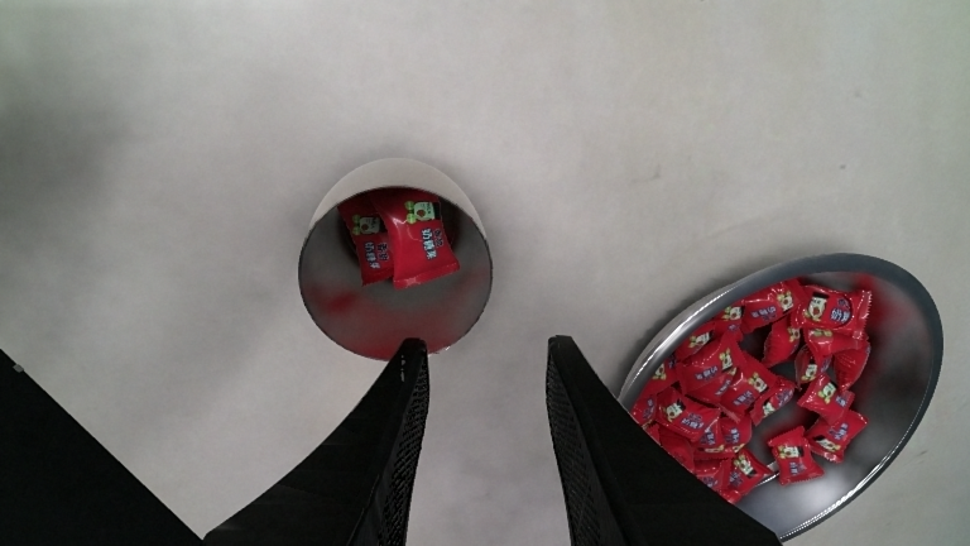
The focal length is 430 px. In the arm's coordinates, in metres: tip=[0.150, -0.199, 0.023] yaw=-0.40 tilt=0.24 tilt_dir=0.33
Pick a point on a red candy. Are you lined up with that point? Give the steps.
Red candy: at (764, 406)
Going straight down, the gripper lands at: (457, 270)
Offset right in the image ~ 0.210 m
Offset up in the image ~ -0.121 m
Image right, in the arm's axes = (cos(yaw), sin(yaw)) = (cos(-0.40), sin(-0.40)) = (0.921, -0.389)
Image up, in the arm's axes = (-sin(yaw), cos(yaw)) = (0.389, 0.921)
Move = offset right * image right + offset up * image up = 0.210 * (0.921, -0.389) + (-0.121) * (0.389, 0.921) = (0.146, -0.193) m
New position = tip + move = (0.150, -0.199) + (0.146, -0.193) = (0.296, -0.392) m
Distance to move = sqrt(0.146**2 + (-0.193)**2) = 0.242 m
Lined up (within 0.02 m)? 0.242 >= 0.02, so no
